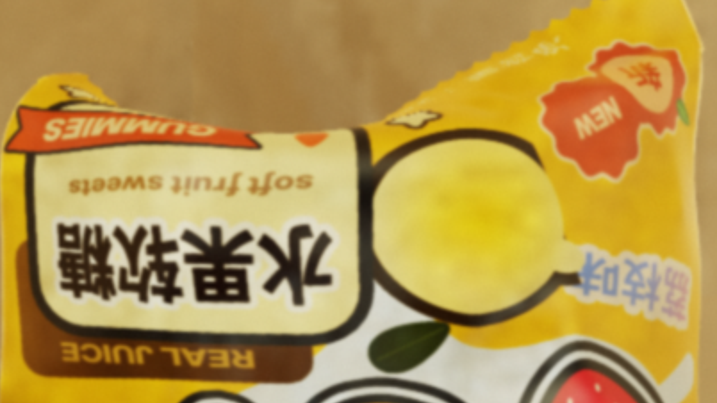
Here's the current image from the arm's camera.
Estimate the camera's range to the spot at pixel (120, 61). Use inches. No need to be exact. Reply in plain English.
The range from the camera to the spot at pixel (120, 61) is 14 inches.

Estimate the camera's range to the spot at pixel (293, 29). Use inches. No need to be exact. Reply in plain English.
The range from the camera to the spot at pixel (293, 29) is 16 inches.

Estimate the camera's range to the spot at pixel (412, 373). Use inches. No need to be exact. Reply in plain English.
The range from the camera to the spot at pixel (412, 373) is 4 inches.

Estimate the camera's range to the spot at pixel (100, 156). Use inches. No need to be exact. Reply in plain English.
The range from the camera to the spot at pixel (100, 156) is 4 inches.

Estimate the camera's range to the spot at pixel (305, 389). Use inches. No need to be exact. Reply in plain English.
The range from the camera to the spot at pixel (305, 389) is 4 inches.

